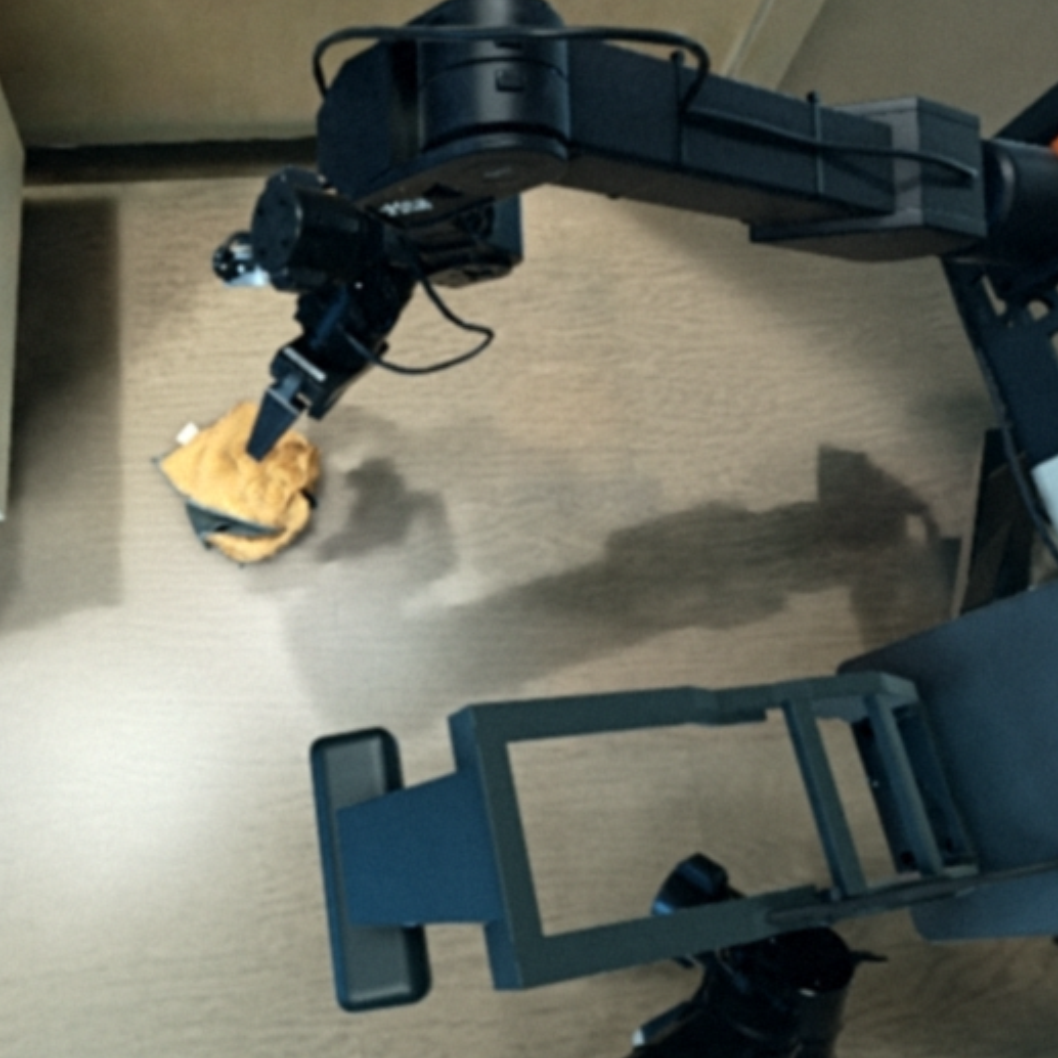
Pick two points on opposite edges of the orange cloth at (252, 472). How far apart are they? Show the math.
Real span: about 12.7 cm
Opposite edges: (190, 522), (300, 434)
Span in the image = sqrt((300 - 190)^2 + (522 - 434)^2) = 141 px
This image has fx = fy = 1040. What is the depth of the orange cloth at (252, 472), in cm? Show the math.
Depth = focal length * real span / span in the image = 1040 * 12.7 / 141 = 93.7 cm
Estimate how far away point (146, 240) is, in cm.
105.6
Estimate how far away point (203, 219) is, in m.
1.07
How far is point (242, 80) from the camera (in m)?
0.97
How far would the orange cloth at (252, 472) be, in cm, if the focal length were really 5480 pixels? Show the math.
Depth = focal length * real span / span in the image = 5480 * 12.7 / 141 = 493.6 cm
